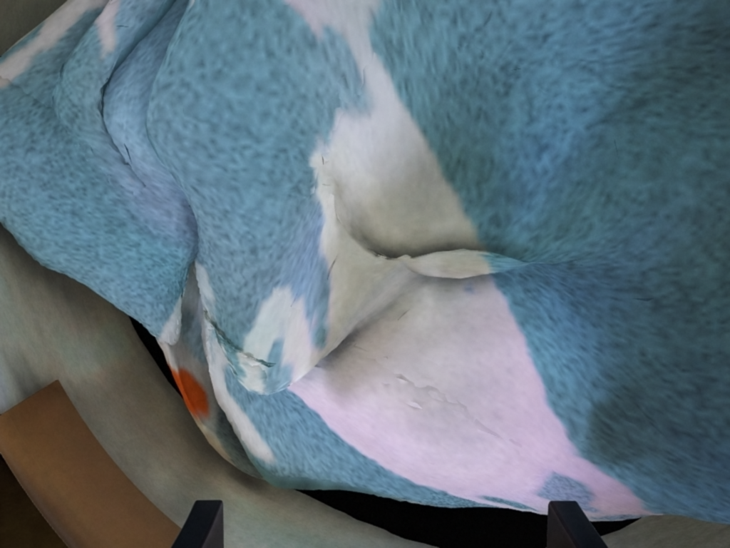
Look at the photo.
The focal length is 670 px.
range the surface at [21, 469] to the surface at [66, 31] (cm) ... 15.8
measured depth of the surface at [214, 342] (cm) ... 29.0
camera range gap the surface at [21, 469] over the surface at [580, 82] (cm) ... 6.5
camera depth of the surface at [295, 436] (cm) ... 28.4
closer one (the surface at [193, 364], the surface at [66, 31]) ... surface at [66, 31]
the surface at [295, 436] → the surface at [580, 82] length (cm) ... 18.0
